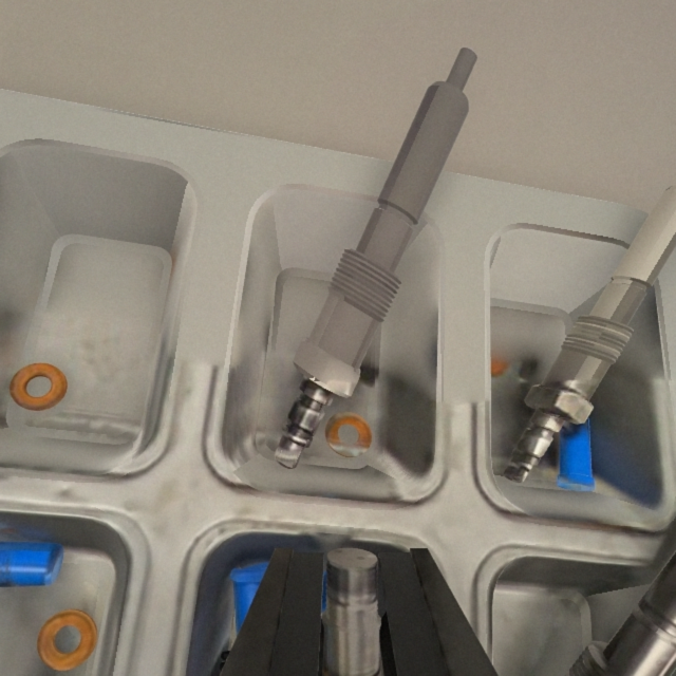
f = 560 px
Input: Which way is the copper washer @ (74, 616), left or right of the gripper jaws?
Output: Left
Input: left or right of the jaws: the blue plastic cap @ (20, 557)
Output: Left
Input: How far laterally do the gripper fingers have to travel to be aligned with the metal injector @ (373, 274)?
Output: Right 0.7 centimetres
Input: How big a vertical shift, in the end effector's frame, aims the gripper at the metal injector @ (373, 274)?
Output: Up 8.0 centimetres
Input: Please estimate how far the metal injector @ (373, 274) lies ahead of the gripper tips along its pointing axis.
Output: 3.8 centimetres
Input: Using the camera on my hand, how far up or down is the copper washer @ (74, 616) from where I point?
Output: Down 2.0 centimetres
Input: how far in front of the tool tip is the copper washer @ (74, 616), along the approach
Output: 2.9 centimetres
